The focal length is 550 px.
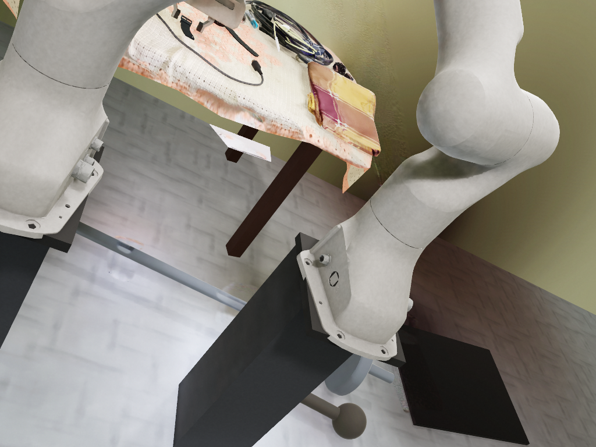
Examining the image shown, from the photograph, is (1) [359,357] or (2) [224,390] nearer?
(2) [224,390]

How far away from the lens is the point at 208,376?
1058 millimetres

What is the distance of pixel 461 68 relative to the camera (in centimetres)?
65.4

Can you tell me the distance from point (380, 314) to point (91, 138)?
44.5cm

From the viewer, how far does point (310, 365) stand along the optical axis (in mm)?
938

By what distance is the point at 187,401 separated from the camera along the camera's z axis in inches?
43.33

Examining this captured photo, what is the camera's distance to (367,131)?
4.568 feet

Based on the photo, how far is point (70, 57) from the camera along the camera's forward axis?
1.894ft

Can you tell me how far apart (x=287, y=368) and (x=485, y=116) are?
0.533m

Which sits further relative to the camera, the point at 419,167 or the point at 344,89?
the point at 344,89

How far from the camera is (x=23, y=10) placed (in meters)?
0.572

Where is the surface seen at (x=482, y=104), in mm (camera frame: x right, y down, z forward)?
(209, -135, 627)

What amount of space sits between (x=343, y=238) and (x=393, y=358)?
0.634 ft

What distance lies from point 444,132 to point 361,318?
0.933ft

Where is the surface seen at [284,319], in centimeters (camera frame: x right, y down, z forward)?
(-2.1, 15.2, 87.5)

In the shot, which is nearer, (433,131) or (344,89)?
(433,131)

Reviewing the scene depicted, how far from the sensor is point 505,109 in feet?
2.122

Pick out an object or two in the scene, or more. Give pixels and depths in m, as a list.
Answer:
- long grey braided cable (256, 68): 1.309 m
- folded checked cloth (333, 93): 1.429 m
- dumbbell (348, 419): 1.294 m
